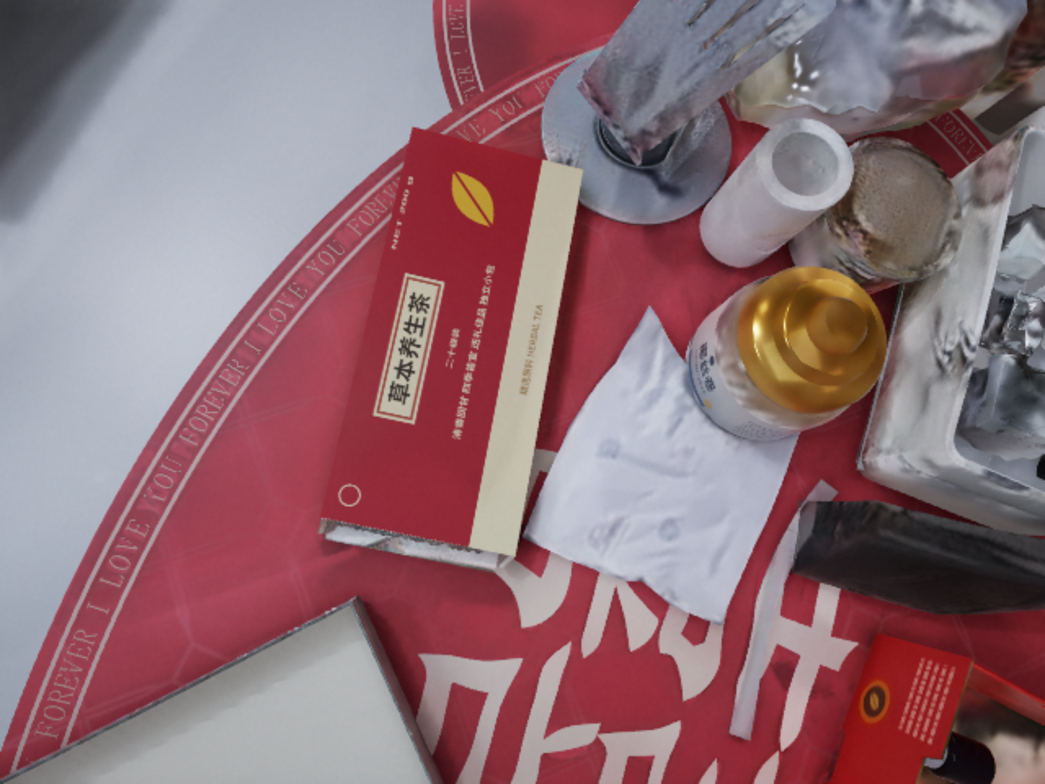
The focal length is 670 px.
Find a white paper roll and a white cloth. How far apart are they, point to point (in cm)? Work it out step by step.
White paper roll: pixel (791, 198), depth ≈ 41.7 cm
White cloth: pixel (642, 507), depth ≈ 46.6 cm
Offset across the image ≈ 21.8 cm
Depth offset = 46.6 - 41.7 = 4.9 cm
Total distance = sqrt(offset across the image^2 + depth offset^2) = sqrt(21.8^2 + 4.9^2) = 22.3 cm
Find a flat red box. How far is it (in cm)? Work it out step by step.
Position in the image: (426, 453)
Edge pixels: (413, 556), (495, 147)
Size in the image = sqrt((495 - 413)^2 + (556 - 147)^2) = 417 px
Actual size ≈ 29.3 cm
Depth = focal length * actual size / size in the image = 670 * 29.3 / 417 = 47.1 cm
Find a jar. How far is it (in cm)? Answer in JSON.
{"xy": [743, 415], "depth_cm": 44.4}
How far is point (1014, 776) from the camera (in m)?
0.47
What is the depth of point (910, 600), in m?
0.45
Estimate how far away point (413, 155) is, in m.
0.47
